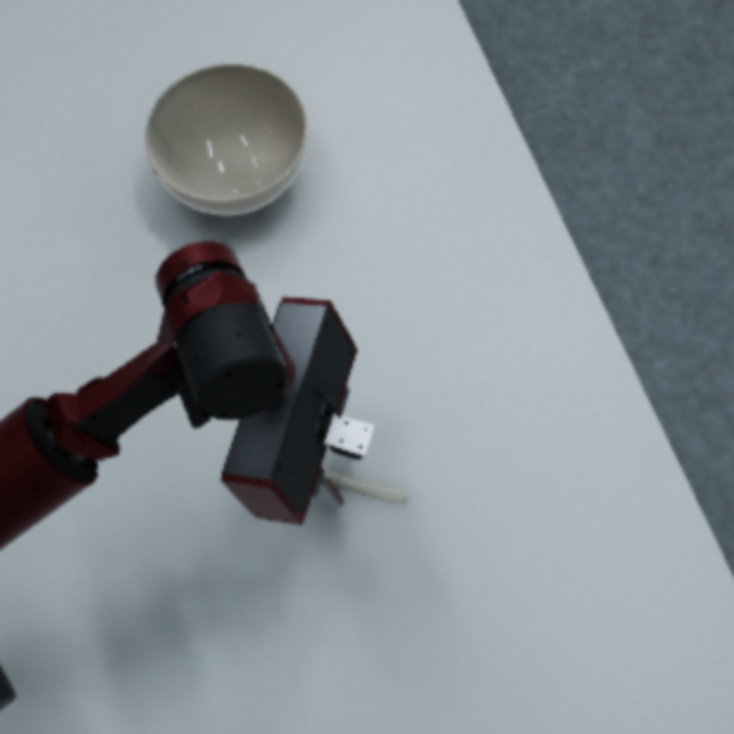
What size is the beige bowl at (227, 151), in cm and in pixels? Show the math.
Physical span: about 15.1 cm
Edge pixels: (145, 138), (307, 138)
Apparent span = 307 - 145 = 162 px
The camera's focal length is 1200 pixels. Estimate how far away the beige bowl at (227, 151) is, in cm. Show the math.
Distance = focal length * physical span / apparent span = 1200 * 15.1 / 162 = 111.9 cm
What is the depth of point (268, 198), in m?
1.098
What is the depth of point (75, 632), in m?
1.033
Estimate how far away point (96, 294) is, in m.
1.136
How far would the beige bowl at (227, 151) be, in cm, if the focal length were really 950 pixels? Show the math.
Distance = focal length * physical span / apparent span = 950 * 15.1 / 162 = 88.5 cm
